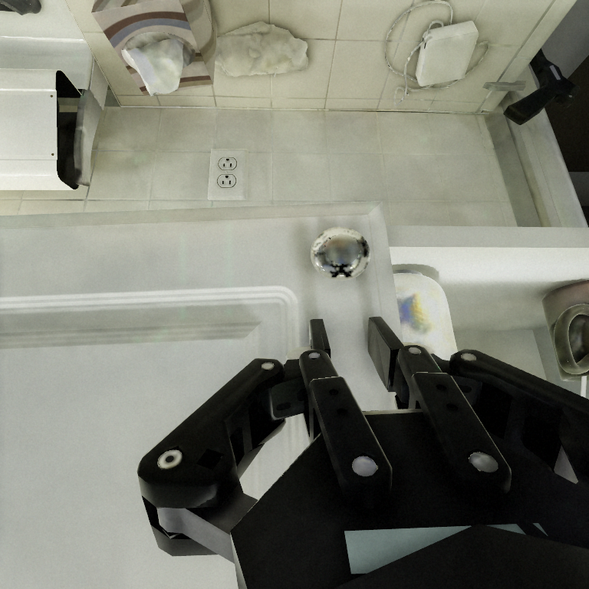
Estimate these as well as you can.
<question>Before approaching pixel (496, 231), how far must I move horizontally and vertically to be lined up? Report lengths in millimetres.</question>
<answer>right by 130 millimetres, up by 45 millimetres</answer>
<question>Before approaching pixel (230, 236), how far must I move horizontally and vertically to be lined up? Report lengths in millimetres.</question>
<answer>left by 67 millimetres, up by 47 millimetres</answer>
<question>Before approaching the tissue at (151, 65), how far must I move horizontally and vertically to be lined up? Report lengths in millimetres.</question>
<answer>left by 204 millimetres, up by 226 millimetres</answer>
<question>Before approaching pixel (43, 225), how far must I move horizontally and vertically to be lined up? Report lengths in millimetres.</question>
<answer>left by 186 millimetres, up by 53 millimetres</answer>
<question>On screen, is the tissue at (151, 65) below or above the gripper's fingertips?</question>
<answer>above</answer>
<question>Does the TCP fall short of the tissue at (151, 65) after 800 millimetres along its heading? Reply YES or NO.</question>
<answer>NO</answer>
